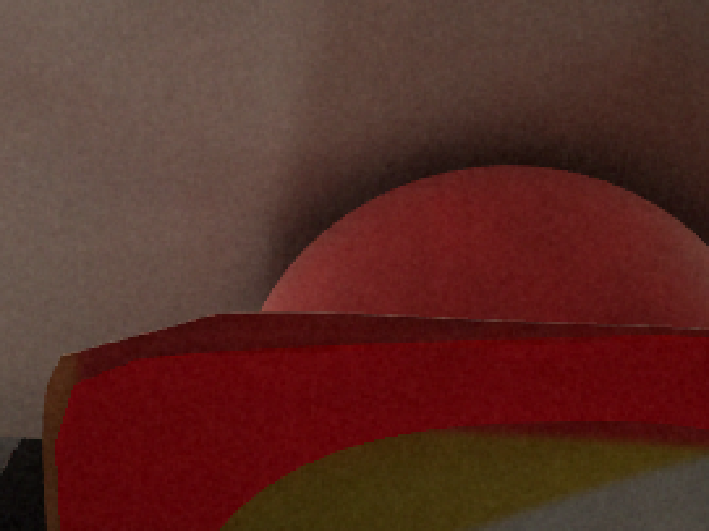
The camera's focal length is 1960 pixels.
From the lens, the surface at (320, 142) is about 0.18 meters away.
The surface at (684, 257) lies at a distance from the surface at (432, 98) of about 0.03 meters.
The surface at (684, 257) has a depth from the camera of 0.16 meters.
